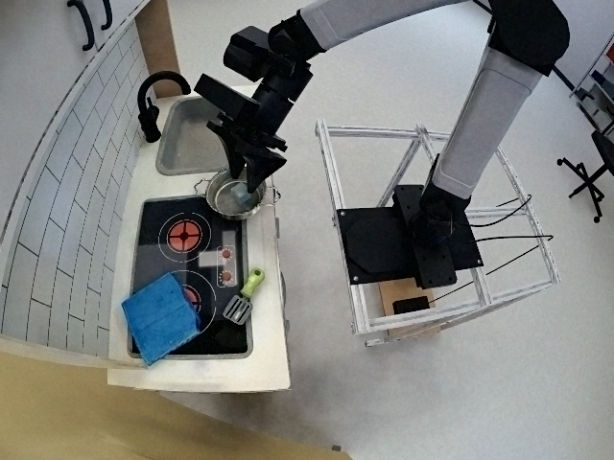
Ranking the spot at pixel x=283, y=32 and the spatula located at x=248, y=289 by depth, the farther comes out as the spatula located at x=248, y=289.
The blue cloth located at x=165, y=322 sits 37.4cm from the camera.
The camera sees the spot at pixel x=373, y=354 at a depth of 103.3cm.
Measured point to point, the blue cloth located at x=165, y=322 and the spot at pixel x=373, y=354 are 87.6cm apart.
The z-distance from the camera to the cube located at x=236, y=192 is 46.6cm.
